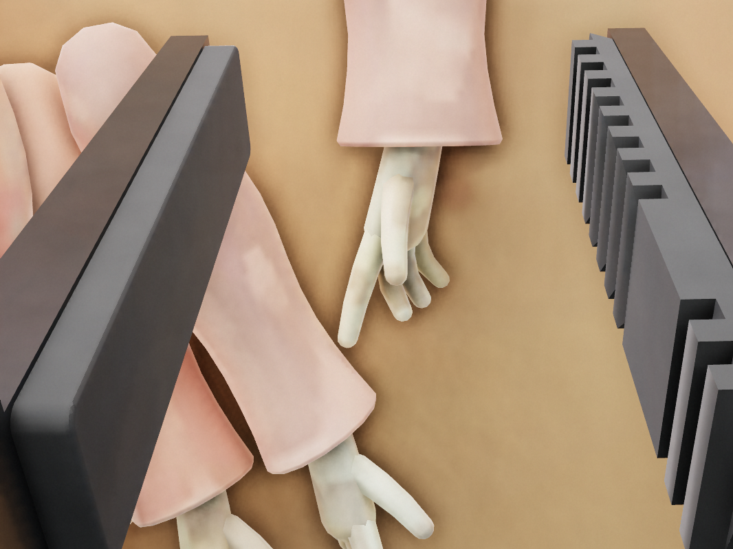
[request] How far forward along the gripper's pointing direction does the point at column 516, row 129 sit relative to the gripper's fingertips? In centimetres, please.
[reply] 3.6 centimetres
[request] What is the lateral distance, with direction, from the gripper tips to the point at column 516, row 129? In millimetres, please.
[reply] 15 millimetres right
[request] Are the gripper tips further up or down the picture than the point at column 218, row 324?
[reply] up
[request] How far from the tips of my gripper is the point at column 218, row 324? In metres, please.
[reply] 0.041 metres
